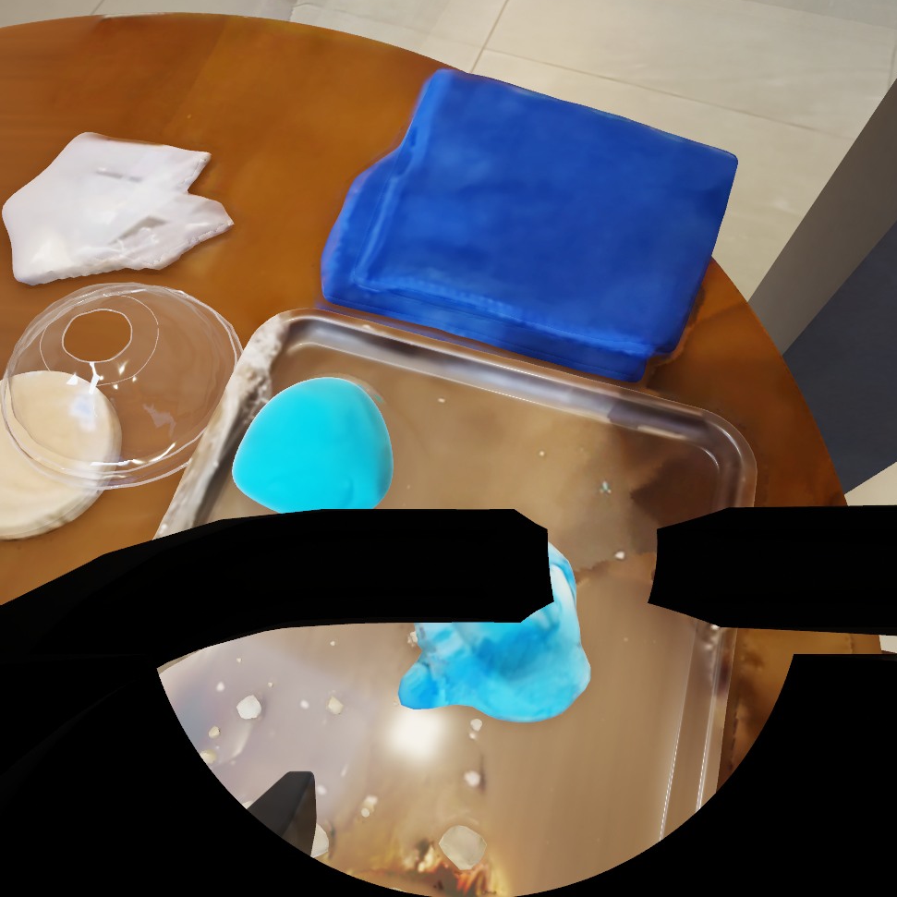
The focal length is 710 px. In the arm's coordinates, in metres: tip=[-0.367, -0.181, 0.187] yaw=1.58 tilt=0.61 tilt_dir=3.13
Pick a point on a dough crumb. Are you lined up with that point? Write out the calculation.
Dough crumb: at (467, 851)
Where the gripper would land if it went straight down: (496, 768)
Error right in the image ~ -0.009 m
Error up in the image ~ -0.022 m
Image right, in the arm's axes = (cos(yaw), sin(yaw)) = (cos(1.58), sin(1.58)) = (-0.009, 1.000)
Image up, in the arm's axes = (-sin(yaw), cos(yaw)) = (-1.000, -0.009)
Move = error right * image right + error up * image up = -0.009 * (-0.009, 1.000) + (-0.022) * (-1.000, -0.009) = (0.022, -0.009) m
Goal = tip + move = (-0.367, -0.181) + (0.022, -0.009) = (-0.345, -0.190) m
Distance to move = sqrt(0.022**2 + (-0.009)**2) = 0.024 m
Lined up (within 0.02 m)? 0.024 >= 0.02, so no
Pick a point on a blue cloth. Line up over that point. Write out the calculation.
Blue cloth: at (587, 287)
Where the gripper would land if it went straight down: (496, 768)
Error right in the image ~ 0.040 m
Error up in the image ~ 0.184 m
Image right, in the arm's axes = (cos(yaw), sin(yaw)) = (cos(1.58), sin(1.58)) = (-0.009, 1.000)
Image up, in the arm's axes = (-sin(yaw), cos(yaw)) = (-1.000, -0.009)
Move = error right * image right + error up * image up = 0.040 * (-0.009, 1.000) + 0.184 * (-1.000, -0.009) = (-0.184, 0.038) m
Goal = tip + move = (-0.367, -0.181) + (-0.184, 0.038) = (-0.551, -0.143) m
Distance to move = sqrt((-0.184)**2 + 0.038**2) = 0.188 m
Already lined up (within 0.02 m)? 0.188 >= 0.02, so no
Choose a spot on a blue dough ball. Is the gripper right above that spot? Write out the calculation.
Blue dough ball: at (329, 444)
Where the gripper would land if it went straight down: (496, 768)
Error right in the image ~ -0.057 m
Error up in the image ~ 0.099 m
Image right, in the arm's axes = (cos(yaw), sin(yaw)) = (cos(1.58), sin(1.58)) = (-0.009, 1.000)
Image up, in the arm's axes = (-sin(yaw), cos(yaw)) = (-1.000, -0.009)
Move = error right * image right + error up * image up = -0.057 * (-0.009, 1.000) + 0.099 * (-1.000, -0.009) = (-0.098, -0.058) m
Goal = tip + move = (-0.367, -0.181) + (-0.098, -0.058) = (-0.465, -0.239) m
Distance to move = sqrt((-0.098)**2 + (-0.058)**2) = 0.114 m
Lined up (within 0.02 m)? 0.114 >= 0.02, so no
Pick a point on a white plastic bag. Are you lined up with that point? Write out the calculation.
White plastic bag: at (83, 200)
Where the gripper would land if it went straight down: (496, 768)
Error right in the image ~ -0.180 m
Error up in the image ~ 0.225 m
Image right, in the arm's axes = (cos(yaw), sin(yaw)) = (cos(1.58), sin(1.58)) = (-0.009, 1.000)
Image up, in the arm's axes = (-sin(yaw), cos(yaw)) = (-1.000, -0.009)
Move = error right * image right + error up * image up = -0.180 * (-0.009, 1.000) + 0.225 * (-1.000, -0.009) = (-0.223, -0.182) m
Goal = tip + move = (-0.367, -0.181) + (-0.223, -0.182) = (-0.590, -0.363) m
Distance to move = sqrt((-0.223)**2 + (-0.182)**2) = 0.288 m
Lined up (within 0.02 m)? 0.288 >= 0.02, so no
